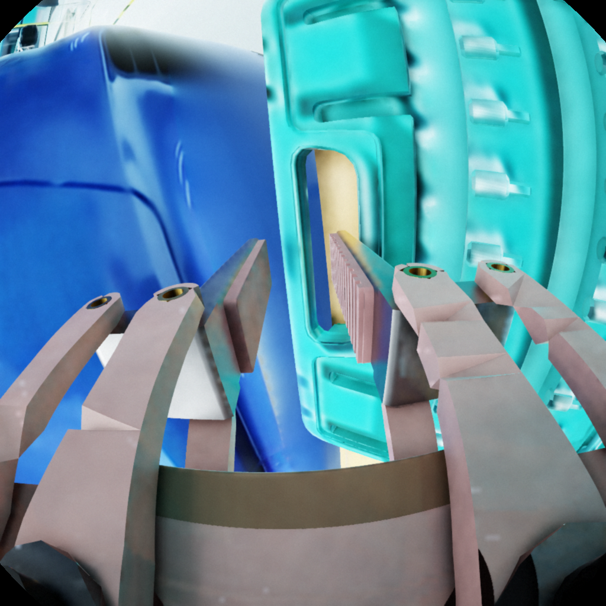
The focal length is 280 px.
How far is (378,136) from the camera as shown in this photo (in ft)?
0.27

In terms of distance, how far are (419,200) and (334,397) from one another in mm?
110

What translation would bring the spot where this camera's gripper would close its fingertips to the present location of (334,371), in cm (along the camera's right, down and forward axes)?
(1.8, 5.2, 3.1)

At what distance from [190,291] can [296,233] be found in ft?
0.24

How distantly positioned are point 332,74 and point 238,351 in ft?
0.33

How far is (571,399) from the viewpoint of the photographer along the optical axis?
2.84 inches

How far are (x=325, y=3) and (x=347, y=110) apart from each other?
5.0cm

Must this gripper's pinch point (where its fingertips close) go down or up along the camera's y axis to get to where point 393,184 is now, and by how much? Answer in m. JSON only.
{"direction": "up", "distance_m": 0.024}

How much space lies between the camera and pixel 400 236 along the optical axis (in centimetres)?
9.3

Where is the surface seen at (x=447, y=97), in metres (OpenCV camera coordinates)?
(0.050, -0.071, 0.067)

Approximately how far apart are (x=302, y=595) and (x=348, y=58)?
12.4cm

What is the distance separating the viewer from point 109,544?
0.030 ft

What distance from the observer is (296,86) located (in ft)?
0.28

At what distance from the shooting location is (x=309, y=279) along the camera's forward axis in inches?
4.94

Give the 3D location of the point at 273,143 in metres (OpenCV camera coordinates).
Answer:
(-0.012, -0.065, 0.098)

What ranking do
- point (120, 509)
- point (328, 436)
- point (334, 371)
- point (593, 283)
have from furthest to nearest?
point (328, 436) > point (334, 371) > point (593, 283) > point (120, 509)

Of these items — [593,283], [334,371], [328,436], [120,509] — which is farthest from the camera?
[328,436]

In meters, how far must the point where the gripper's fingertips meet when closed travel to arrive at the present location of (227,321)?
0.06

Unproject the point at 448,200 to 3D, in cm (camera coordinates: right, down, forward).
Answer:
(5.2, -3.7, 8.5)

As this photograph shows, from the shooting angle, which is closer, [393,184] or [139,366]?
[139,366]

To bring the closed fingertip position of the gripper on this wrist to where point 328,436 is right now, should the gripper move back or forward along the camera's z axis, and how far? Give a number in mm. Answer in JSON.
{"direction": "forward", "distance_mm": 55}

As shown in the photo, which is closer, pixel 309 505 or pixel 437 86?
pixel 309 505

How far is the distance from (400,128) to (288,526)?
102mm

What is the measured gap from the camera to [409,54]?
65 millimetres

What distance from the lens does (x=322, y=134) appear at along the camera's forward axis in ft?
0.29

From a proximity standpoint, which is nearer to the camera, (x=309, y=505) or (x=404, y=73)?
(x=309, y=505)

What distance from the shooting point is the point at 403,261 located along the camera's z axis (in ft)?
0.32
